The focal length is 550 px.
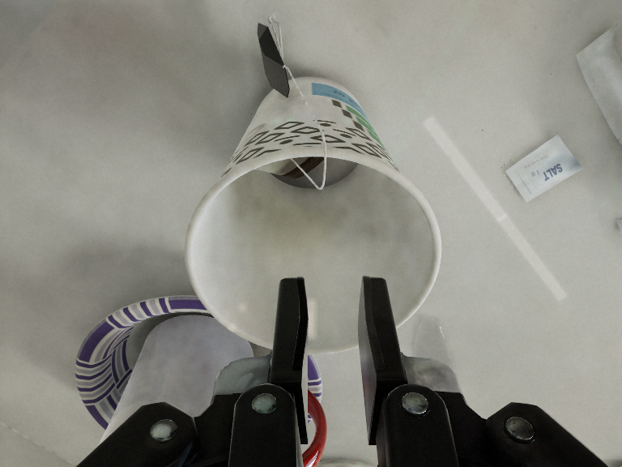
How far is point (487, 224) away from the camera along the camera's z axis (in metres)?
0.320

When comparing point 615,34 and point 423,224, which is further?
point 615,34

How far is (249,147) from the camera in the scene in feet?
0.654

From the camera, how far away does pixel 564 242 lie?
1.073ft

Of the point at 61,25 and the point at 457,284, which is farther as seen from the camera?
the point at 457,284

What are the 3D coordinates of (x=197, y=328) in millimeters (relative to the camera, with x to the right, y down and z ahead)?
(-69, 58, 337)

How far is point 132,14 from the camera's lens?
256mm

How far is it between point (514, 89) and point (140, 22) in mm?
184

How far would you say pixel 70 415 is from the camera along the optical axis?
1.348 ft

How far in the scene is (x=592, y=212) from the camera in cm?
31.6

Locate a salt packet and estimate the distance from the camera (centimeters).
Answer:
(543,174), 29.9 centimeters

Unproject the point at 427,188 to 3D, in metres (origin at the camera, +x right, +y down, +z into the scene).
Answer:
(0.065, -0.025, 0.307)

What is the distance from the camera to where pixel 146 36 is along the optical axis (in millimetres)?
262

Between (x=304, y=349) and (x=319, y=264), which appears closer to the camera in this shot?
(x=304, y=349)

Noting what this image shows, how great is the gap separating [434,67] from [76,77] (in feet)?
0.577

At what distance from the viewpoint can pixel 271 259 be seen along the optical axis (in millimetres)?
250

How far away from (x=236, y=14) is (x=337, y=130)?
99 mm

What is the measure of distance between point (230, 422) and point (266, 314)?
0.377 feet
